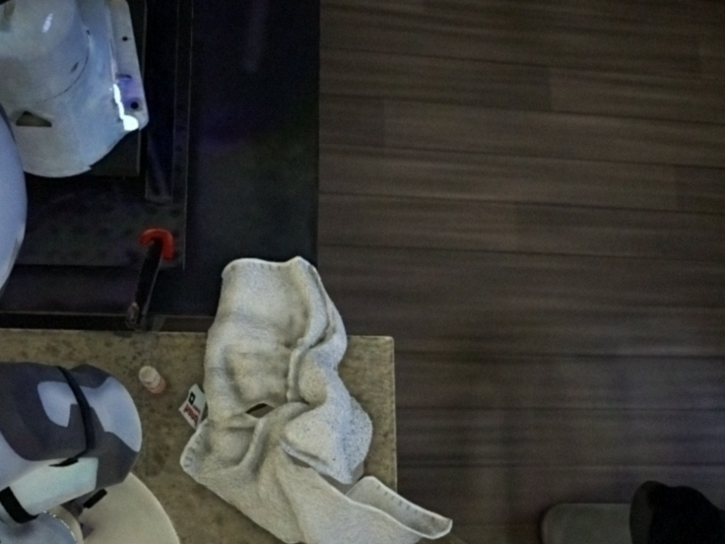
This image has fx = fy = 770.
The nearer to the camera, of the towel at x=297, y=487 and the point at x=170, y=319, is the towel at x=297, y=487.
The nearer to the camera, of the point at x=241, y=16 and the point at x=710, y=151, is the point at x=241, y=16.
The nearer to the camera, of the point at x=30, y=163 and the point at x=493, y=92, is the point at x=30, y=163.
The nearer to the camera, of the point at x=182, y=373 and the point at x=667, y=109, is the point at x=182, y=373.
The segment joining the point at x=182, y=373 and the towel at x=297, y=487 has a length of 18 centimetres.
